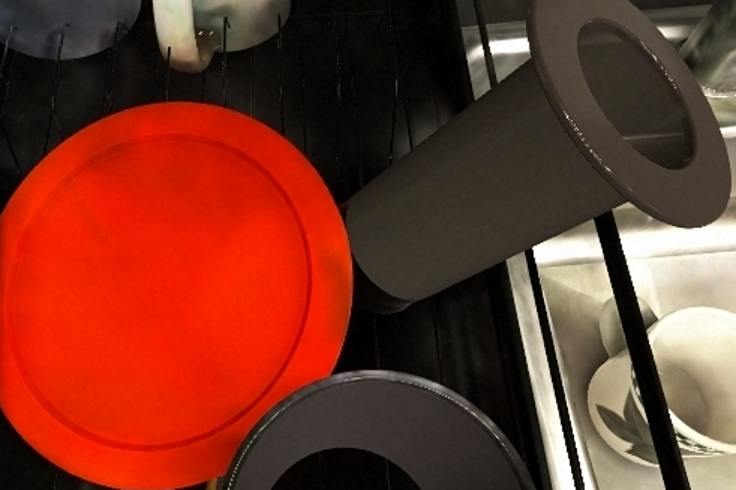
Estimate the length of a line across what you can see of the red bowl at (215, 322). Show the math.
Actual size ~ 15.6 cm
Edges: (15, 428), (304, 156)
Size in the image = sqrt((304 - 15)**2 + (428 - 156)**2) = 397 px
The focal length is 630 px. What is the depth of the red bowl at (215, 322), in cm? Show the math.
Distance = focal length * actual size / size in the image = 630 * 15.6 / 397 = 24.8 cm
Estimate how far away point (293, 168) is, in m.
0.243
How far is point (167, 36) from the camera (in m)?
0.297
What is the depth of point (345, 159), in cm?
34.6
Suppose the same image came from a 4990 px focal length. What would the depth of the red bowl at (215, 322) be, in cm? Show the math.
Distance = focal length * actual size / size in the image = 4990 * 15.6 / 397 = 196.1 cm
